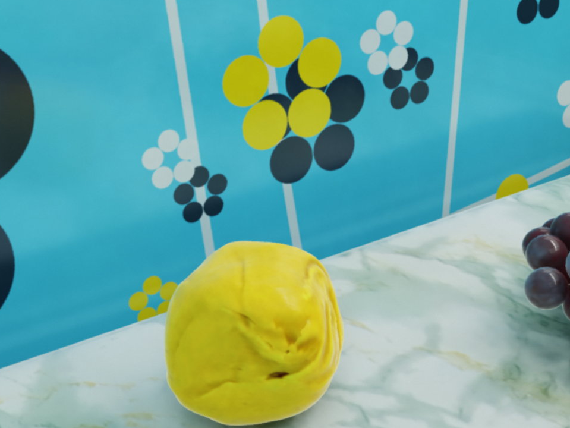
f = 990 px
depth to the yellow fruit at (264, 321) (cm): 36.7
the surface at (293, 361) depth from viewpoint (cm): 37.2
the surface at (344, 304) depth (from camera) (cm): 48.7
the surface at (145, 0) distance to camera (cm): 49.7
the surface at (356, 382) depth (from camera) (cm): 42.8
